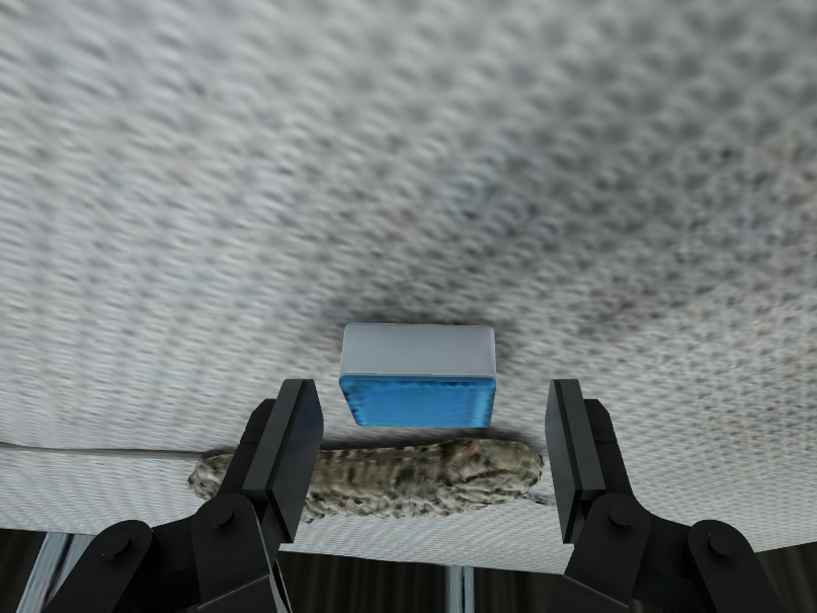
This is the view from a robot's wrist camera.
With respect to the gripper, is the point at [501, 497] located on the left or on the right?
Answer: right
How far ahead, along the approach direction, is the point at [495, 502] from the gripper fingers? Report lengths in millimeters. Just the number.
Answer: 40
how far do I still have to push forward to be even with the point at [501, 497]
Report lengths in millimeters. Just the number.
Answer: 40
